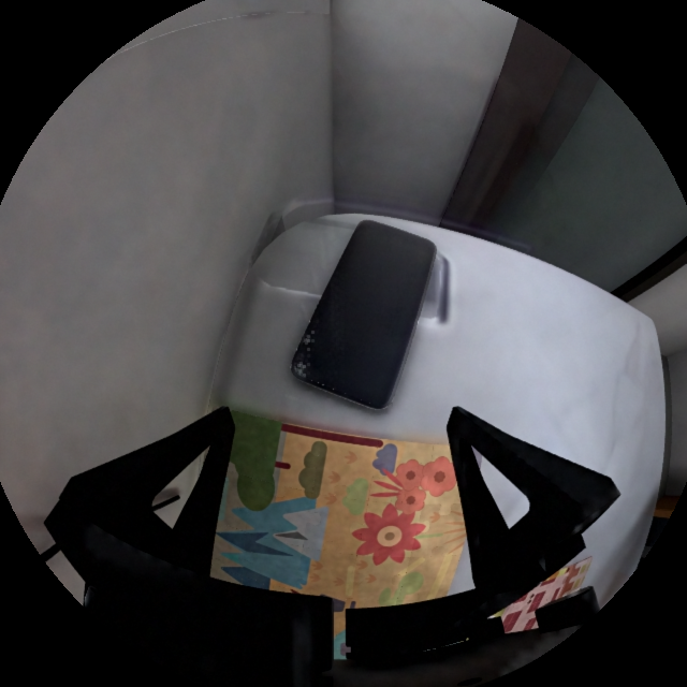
Q1. Distance of the black phone @ (x=347, y=356) from the lens? Round it.
A1. Roughly 8 inches.

Q2. Please compare the surface at (x=362, y=494) and the surface at (x=516, y=346) and say which is nearer to the camera.
A2. The surface at (x=362, y=494) is the nearer one.

Q3. Would the surface at (x=602, y=248) be farther from the viewpoint than the surface at (x=525, y=404)?
A3. Yep

Q4. What is the distance between the camera and the surface at (x=232, y=516)? Round it.
A4. Depth: 6 inches.

Q5. What is the distance between the black phone @ (x=347, y=356) and the surface at (x=602, y=248), measured point to point? Round it.
A5. Somewhere around 41 inches.

Q6. what depth is the surface at (x=259, y=514) at
Round it.
A6. Roughly 7 inches.

